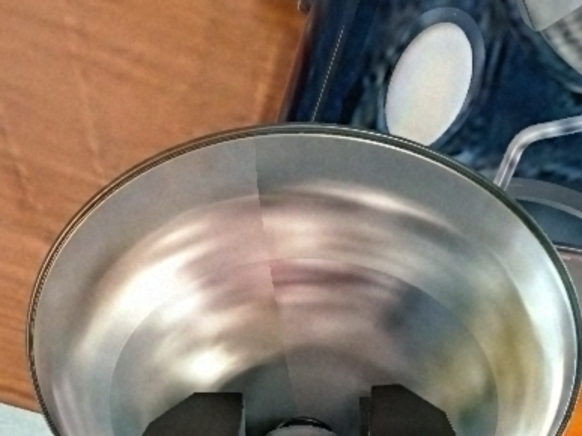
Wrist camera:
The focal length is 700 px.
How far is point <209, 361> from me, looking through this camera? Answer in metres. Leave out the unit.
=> 0.105
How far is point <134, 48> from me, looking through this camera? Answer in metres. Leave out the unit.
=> 0.197
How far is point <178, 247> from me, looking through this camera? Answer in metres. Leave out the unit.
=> 0.101
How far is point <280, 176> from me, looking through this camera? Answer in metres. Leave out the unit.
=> 0.098
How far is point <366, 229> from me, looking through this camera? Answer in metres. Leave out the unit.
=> 0.098
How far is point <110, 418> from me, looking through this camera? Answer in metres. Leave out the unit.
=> 0.115
